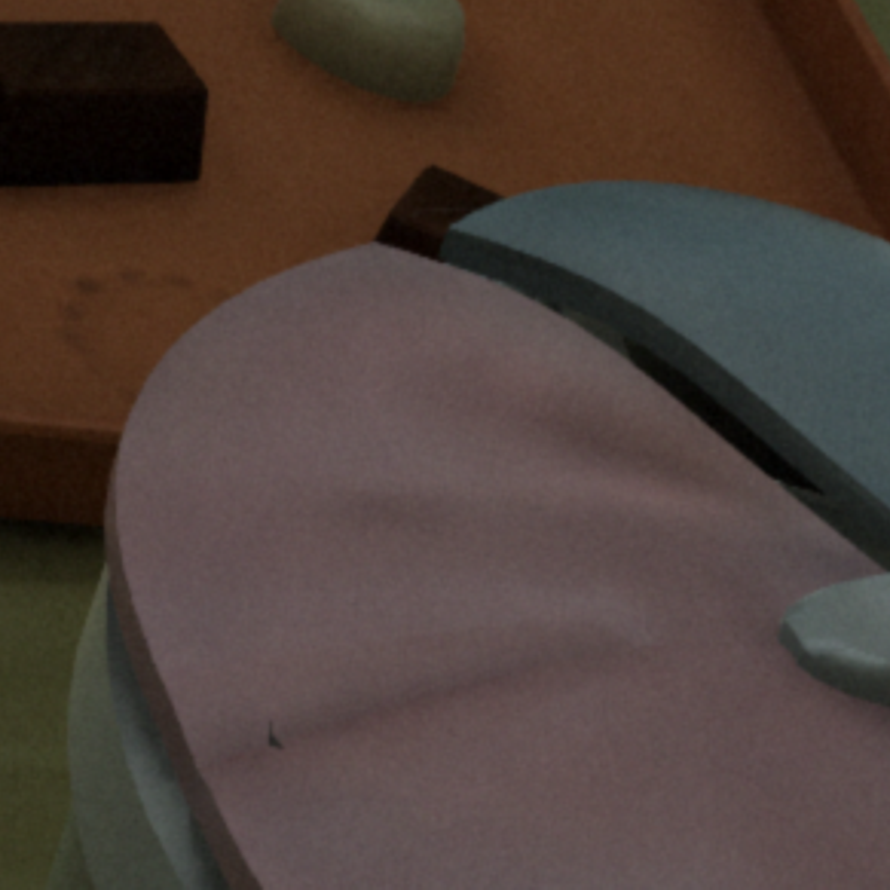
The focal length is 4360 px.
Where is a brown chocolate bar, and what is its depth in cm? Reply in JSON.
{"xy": [84, 108], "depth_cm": 61.1}
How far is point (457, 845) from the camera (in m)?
0.286
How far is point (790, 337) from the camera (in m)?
0.346
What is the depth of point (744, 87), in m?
0.715
